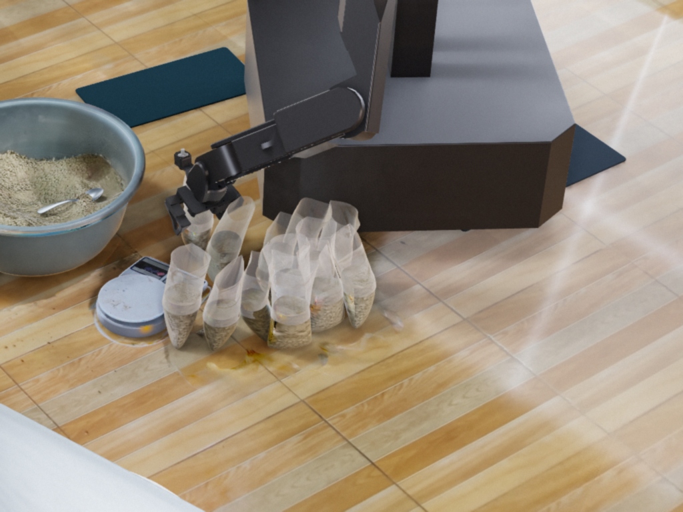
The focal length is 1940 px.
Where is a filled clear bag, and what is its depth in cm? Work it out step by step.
Location: (361, 303)
Opposite edges: (343, 226), (366, 317)
Apparent size = √((366 - 343)² + (317 - 226)²) = 94 px
Real size ≈ 17.8 cm
Depth = focal length · real size / apparent size = 1940 · 17.8 / 94 = 367.4 cm
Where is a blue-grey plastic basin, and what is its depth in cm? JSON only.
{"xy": [47, 122], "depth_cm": 389.6}
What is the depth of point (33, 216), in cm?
382.3
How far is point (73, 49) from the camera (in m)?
4.350
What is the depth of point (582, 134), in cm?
419.7
